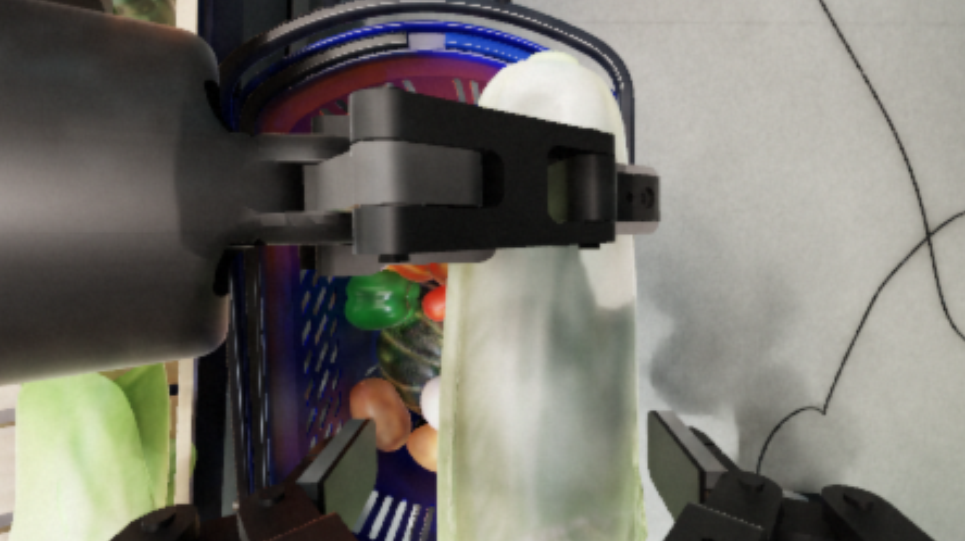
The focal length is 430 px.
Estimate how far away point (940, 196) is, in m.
0.686
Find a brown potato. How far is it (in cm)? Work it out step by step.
Location: (390, 416)
Endpoints: (361, 380), (398, 447)
Size in pixels = √((398 - 361)² + (447 - 380)²) = 77 px
Physical size ≈ 8.7 cm
Depth = focal length × physical size / size in pixels = 430 × 8.7 / 77 = 48.6 cm
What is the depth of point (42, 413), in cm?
27.5
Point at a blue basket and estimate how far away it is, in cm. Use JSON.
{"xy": [374, 51], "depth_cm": 33.4}
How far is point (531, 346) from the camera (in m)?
0.132
